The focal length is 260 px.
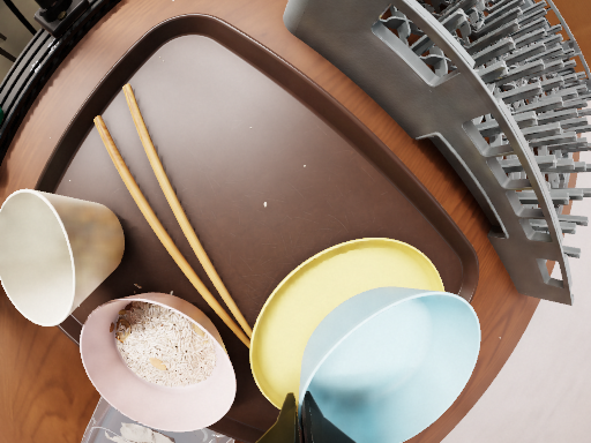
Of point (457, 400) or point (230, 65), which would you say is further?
point (457, 400)

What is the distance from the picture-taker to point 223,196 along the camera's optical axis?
0.598 ft

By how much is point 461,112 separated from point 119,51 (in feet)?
0.942

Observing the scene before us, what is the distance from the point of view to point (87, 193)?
0.158 meters

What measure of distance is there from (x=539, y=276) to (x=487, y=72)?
0.245m

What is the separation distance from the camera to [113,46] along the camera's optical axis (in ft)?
0.499

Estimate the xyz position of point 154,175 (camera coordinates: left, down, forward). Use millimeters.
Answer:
(107, -34, 170)

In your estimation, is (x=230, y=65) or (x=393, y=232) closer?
(x=230, y=65)

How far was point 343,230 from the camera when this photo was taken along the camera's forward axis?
0.664 feet

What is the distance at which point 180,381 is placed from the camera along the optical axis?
17.6 cm

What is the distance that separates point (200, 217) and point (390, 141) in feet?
0.567

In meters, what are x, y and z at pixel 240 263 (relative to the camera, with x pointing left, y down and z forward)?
(0.041, 0.032, 0.188)

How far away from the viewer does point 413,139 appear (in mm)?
215

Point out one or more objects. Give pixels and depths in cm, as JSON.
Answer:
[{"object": "grey dishwasher rack", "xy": [522, 226], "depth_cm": 18.1}, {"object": "white cup", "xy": [77, 242], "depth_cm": 9.4}, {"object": "wooden chopstick", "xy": [120, 165], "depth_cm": 15.7}, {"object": "pale pink bowl", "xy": [219, 396], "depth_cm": 16.0}]

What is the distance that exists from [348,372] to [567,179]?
52.0 centimetres

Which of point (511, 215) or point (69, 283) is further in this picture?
point (511, 215)

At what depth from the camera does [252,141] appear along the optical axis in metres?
0.183

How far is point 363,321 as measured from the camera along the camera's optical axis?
0.101 metres
